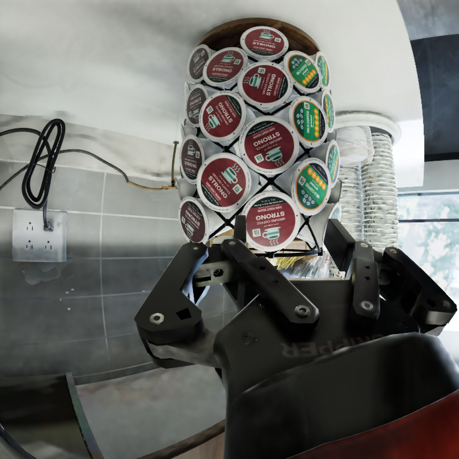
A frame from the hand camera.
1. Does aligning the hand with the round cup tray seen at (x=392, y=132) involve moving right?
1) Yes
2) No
1
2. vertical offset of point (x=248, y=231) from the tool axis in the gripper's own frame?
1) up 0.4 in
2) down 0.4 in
2
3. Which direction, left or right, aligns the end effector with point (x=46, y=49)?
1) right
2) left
2
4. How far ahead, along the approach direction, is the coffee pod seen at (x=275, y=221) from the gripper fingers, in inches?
0.5 in.
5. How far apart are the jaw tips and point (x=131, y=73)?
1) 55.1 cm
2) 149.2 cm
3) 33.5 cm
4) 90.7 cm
3
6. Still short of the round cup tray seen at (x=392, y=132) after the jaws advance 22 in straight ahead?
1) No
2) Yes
1
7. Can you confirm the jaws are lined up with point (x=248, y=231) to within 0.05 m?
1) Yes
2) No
1
